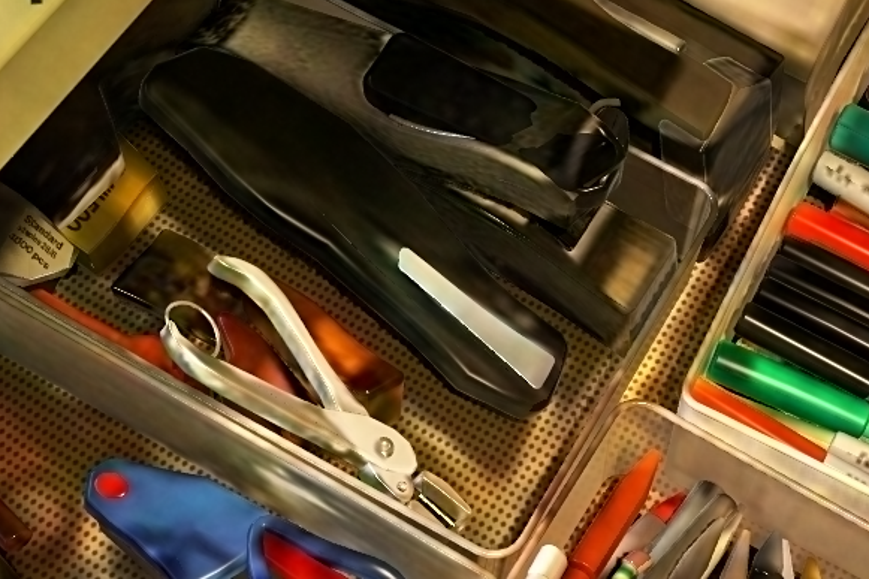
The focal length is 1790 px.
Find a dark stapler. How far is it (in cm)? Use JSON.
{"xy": [503, 350], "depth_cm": 57.5}
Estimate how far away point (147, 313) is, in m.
0.608
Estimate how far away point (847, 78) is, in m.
0.622
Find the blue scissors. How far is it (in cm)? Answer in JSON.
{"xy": [201, 530], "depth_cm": 54.1}
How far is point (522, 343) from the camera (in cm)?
58.1
